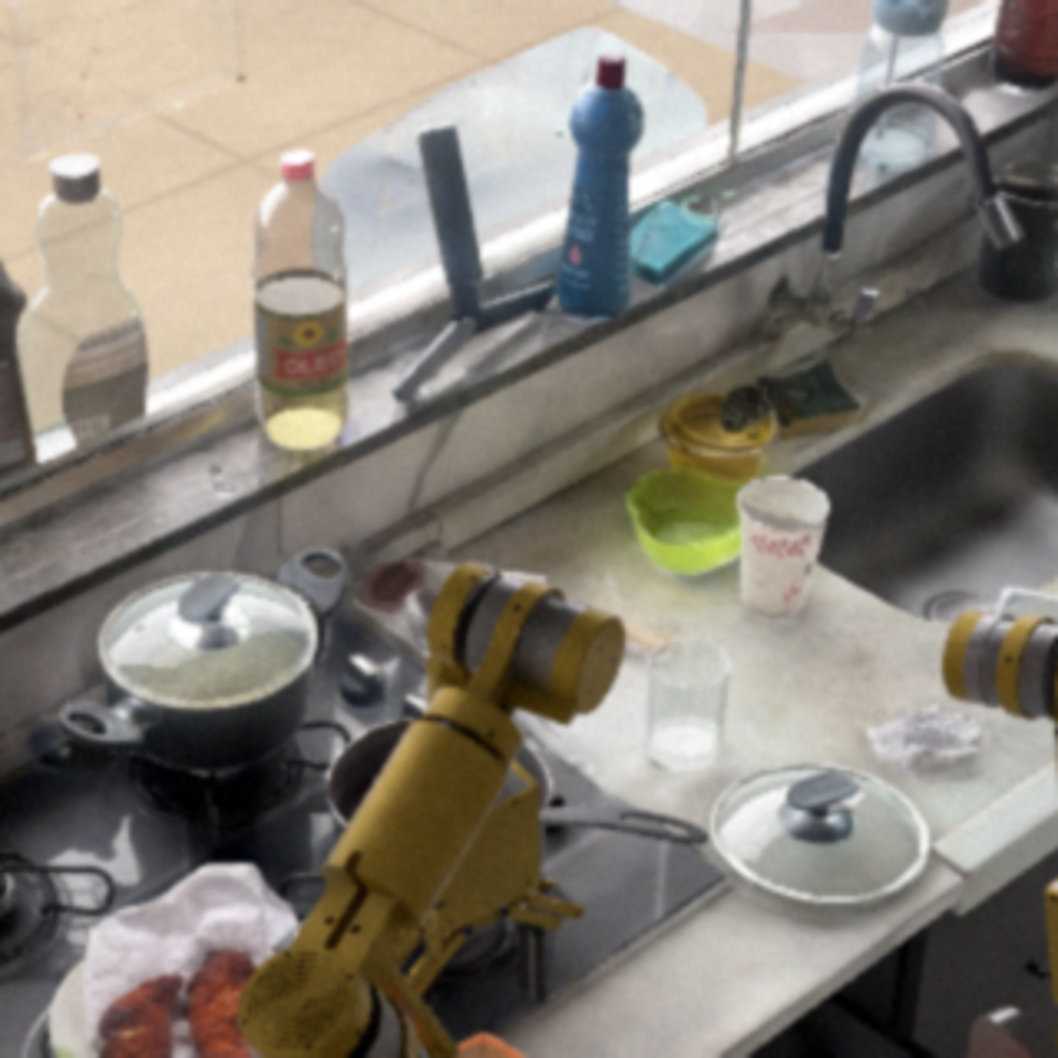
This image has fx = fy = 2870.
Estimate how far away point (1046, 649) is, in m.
1.888
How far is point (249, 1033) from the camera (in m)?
1.606
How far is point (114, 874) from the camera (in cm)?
222.6
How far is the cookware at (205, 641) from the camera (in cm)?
224.8
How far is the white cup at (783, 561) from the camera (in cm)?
250.6
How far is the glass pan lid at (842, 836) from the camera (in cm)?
223.8
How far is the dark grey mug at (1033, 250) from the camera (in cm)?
305.7
